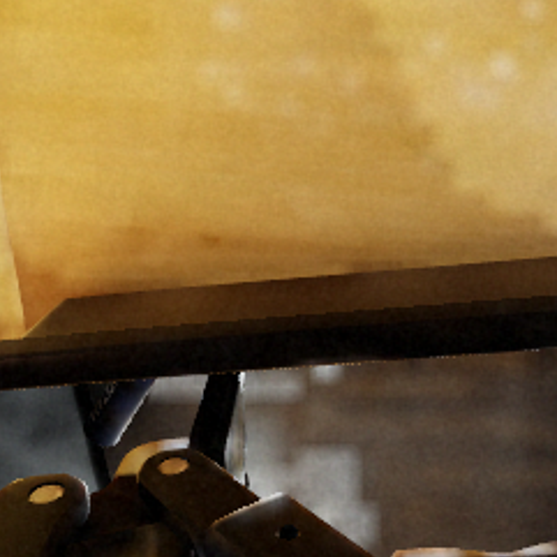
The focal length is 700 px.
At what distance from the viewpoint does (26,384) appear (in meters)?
0.139

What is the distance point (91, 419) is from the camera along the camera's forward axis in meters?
0.190

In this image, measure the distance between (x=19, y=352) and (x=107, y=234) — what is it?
2.22 inches

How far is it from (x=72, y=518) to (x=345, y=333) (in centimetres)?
5.7

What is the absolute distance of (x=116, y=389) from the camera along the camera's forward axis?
0.603ft

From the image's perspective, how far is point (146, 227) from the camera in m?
0.187

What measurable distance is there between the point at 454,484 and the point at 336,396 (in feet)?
0.146

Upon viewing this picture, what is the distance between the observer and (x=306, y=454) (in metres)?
0.200

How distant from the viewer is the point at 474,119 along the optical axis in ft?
0.538

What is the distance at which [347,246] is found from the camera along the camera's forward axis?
184 mm

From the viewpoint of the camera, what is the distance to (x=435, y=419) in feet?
0.633

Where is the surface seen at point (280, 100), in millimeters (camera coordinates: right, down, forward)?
(1, -43, 166)

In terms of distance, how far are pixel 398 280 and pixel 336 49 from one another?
0.057m

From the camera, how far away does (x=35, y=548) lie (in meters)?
0.094

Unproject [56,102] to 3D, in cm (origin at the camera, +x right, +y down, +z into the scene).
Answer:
(-5.4, -4.3, 17.1)

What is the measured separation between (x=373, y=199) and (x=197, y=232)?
4.7 centimetres

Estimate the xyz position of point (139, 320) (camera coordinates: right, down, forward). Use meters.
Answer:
(-0.032, 0.010, 0.164)

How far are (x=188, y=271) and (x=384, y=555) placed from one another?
10.4 centimetres
